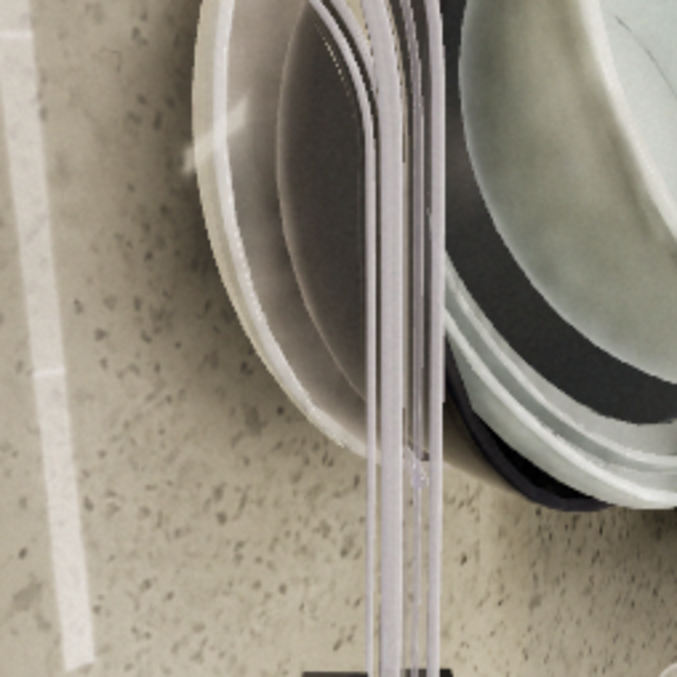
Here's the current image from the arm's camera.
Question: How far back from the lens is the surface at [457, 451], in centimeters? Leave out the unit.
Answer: 27.5

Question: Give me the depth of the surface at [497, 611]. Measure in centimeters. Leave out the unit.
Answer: 42.6

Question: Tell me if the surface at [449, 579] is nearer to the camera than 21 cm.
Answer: No

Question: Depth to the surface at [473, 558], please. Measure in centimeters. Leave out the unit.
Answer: 41.1

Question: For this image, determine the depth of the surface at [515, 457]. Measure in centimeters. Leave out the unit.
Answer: 32.6

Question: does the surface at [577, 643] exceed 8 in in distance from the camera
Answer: Yes

